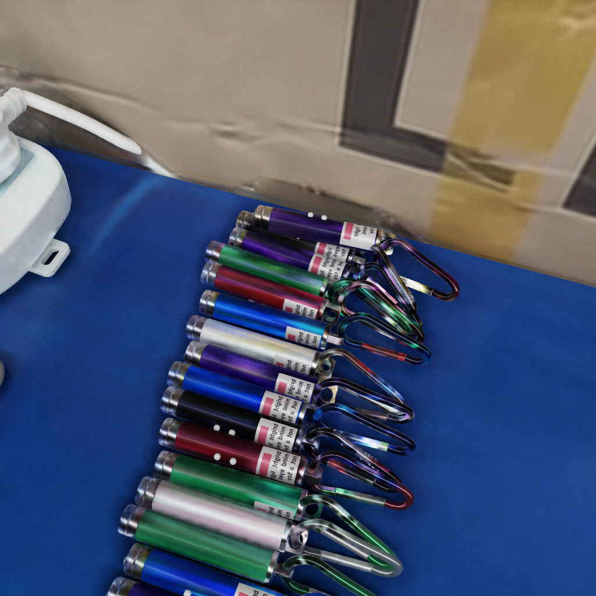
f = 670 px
How far does the blue cylinder at (257, 394) sit from the silver pointer at (174, 506)?
1. 11.6 cm 2. 5.8 cm 3. 8.2 cm 4. 16.3 cm
2
How far does the green pointer at (258, 489) sit from the surface at (239, 201)?
1. 16.5 cm 2. 26.4 cm
1
How far does the purple cylinder at (292, 227) sit from the red laser pointer at (237, 458)?
1. 33.2 cm 2. 11.8 cm 3. 19.7 cm 4. 7.0 cm
2
How far does the surface at (366, 570) sit from the surface at (495, 316)?
1. 6.9 cm 2. 3.4 cm 3. 14.0 cm 4. 28.7 cm
3
How far does the surface at (96, 496) sit from the surface at (530, 137)?
1. 13.3 cm 2. 7.3 cm 3. 24.2 cm 4. 44.0 cm
3
How far does the surface at (59, 311) sit from the surface at (370, 293)?
1. 7.0 cm 2. 33.3 cm 3. 72.5 cm 4. 15.3 cm
4
Camera distance of the red laser pointer at (237, 458)?
1. 28.1 cm 2. 51.0 cm
1
